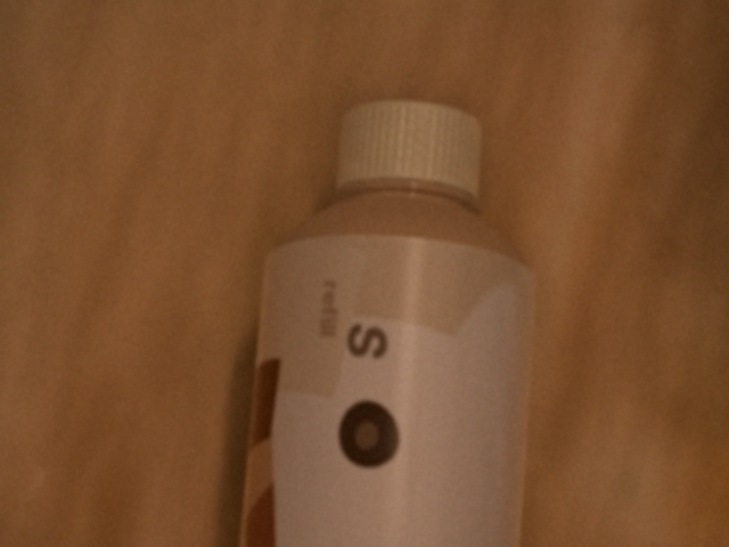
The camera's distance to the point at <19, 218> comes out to 72.3 cm.
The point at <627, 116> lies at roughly 73.8 cm from the camera.
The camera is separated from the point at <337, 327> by 65.5 cm.
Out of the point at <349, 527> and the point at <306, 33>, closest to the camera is the point at <349, 527>.
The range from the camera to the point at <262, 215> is 72.7 cm.
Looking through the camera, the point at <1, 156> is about 72.7 cm away.
